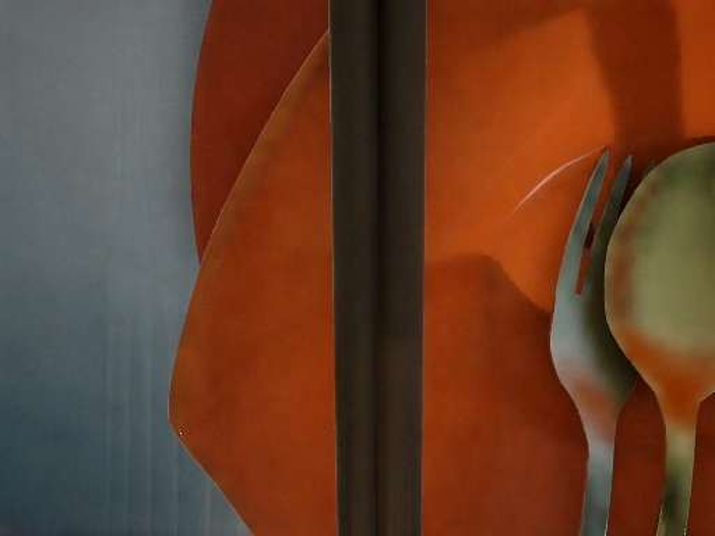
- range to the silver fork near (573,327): 14 cm
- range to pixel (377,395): 6 cm
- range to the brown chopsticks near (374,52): 5 cm
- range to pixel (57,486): 23 cm
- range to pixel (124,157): 18 cm
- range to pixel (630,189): 14 cm
